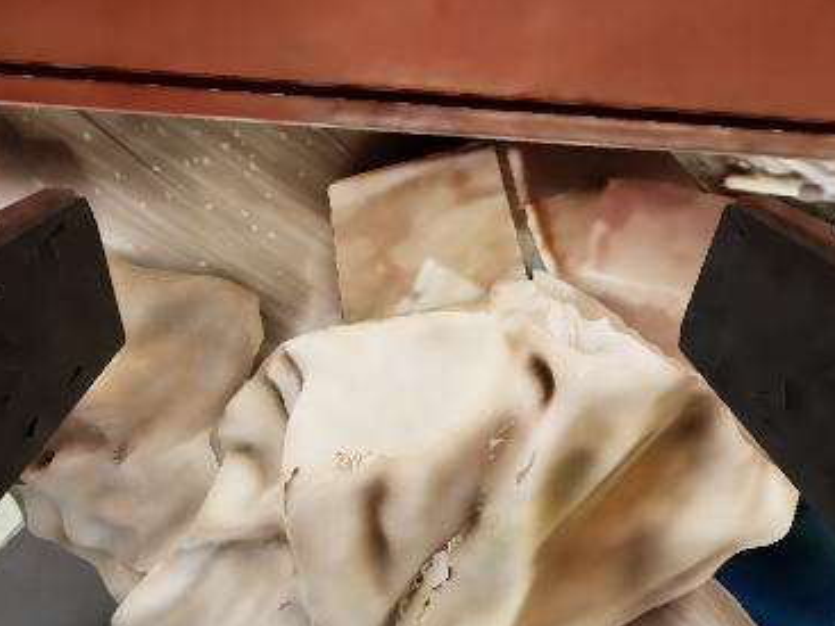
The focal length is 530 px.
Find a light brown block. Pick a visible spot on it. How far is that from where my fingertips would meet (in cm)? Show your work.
Where the fingertips would meet: pixel (404, 274), depth: about 7.9 cm
Light brown block: pixel (381, 235), depth: about 18.3 cm
Ahead = object depth - fingertip depth = 18.3 - 7.9 = 10.4 cm
Right of the fingertips: about -0.4 cm
Down from the fingertips: about -2.2 cm
Total distance = sqrt(ahead^2 + right^2 + down^2) = sqrt(10.4^2 + (-0.4)^2 + (-2.2)^2) = 10.6 cm
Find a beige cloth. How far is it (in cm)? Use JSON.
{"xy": [415, 522], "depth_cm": 11.9}
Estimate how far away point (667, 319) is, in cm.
21.3
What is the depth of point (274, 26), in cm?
14.5
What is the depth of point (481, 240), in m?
0.184
